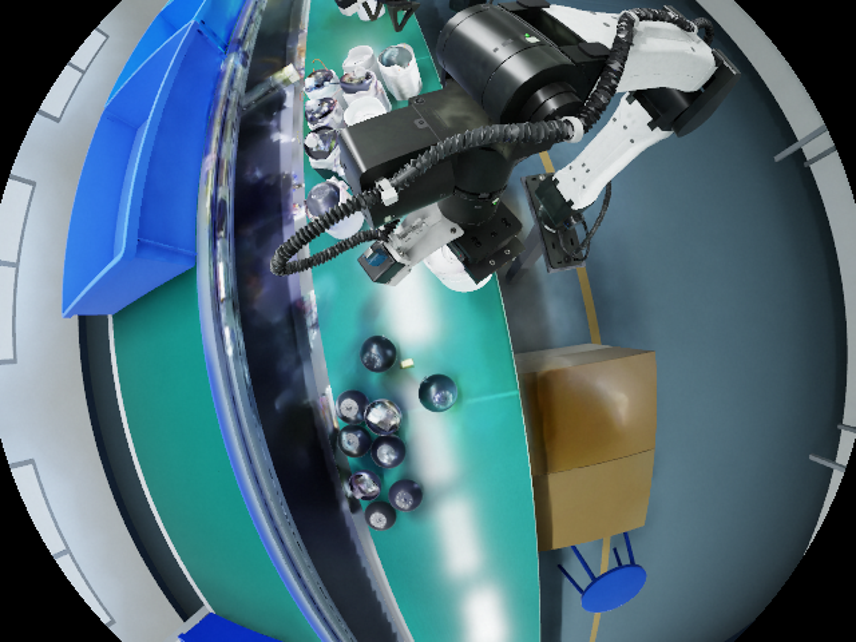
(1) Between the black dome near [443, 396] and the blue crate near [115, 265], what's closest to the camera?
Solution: The blue crate
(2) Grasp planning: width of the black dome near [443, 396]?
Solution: 0.070 m
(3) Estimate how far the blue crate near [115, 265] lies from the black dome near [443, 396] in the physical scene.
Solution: 0.579 m
